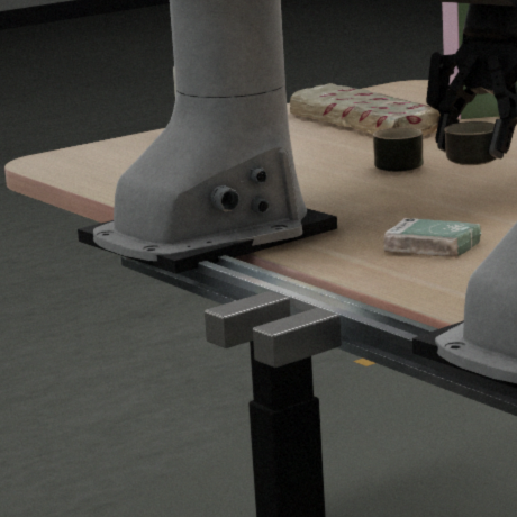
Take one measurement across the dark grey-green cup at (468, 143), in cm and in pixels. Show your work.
Real span ~ 4.8 cm
Edge pixels: (445, 143), (489, 143)
Span in the image = 489 - 445 = 44 px
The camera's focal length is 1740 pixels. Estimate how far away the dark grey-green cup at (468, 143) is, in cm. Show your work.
Distance from the camera = focal length * real span / span in the image = 1740 * 4.8 / 44 = 189.8 cm
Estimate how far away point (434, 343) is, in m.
1.393
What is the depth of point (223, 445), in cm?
305.4
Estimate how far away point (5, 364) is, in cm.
350.5
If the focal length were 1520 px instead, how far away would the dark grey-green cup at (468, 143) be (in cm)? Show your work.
Distance from the camera = focal length * real span / span in the image = 1520 * 4.8 / 44 = 165.8 cm
